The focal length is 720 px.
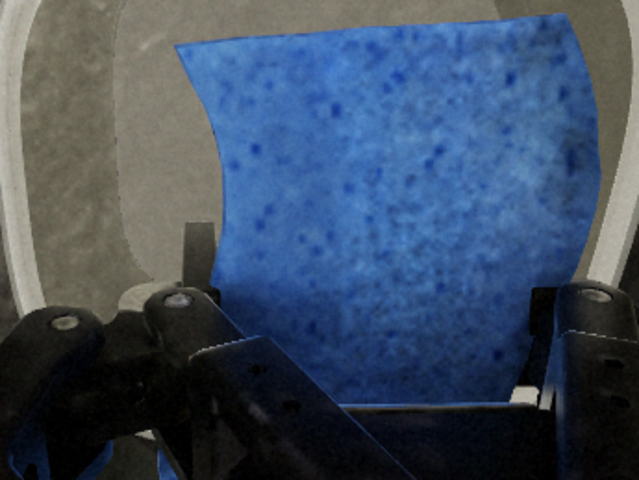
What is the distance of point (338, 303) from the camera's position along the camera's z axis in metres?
0.135

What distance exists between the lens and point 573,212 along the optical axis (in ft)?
0.449

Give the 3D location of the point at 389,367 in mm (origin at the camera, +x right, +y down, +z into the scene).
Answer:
(13, 24, 139)

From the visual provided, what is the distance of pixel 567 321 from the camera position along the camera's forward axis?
0.121m

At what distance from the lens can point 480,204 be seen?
134 mm

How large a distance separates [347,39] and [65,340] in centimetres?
6.8

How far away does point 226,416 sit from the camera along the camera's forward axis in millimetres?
92

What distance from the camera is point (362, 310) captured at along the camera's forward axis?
0.136 m

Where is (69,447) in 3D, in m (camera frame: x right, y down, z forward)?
(-0.042, 0.035, 0.115)

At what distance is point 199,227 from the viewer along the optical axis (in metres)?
0.158

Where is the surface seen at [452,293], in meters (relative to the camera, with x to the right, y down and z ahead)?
(0.024, 0.010, 0.137)

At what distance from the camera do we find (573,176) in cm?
13.6

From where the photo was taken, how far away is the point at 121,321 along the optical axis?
123 mm
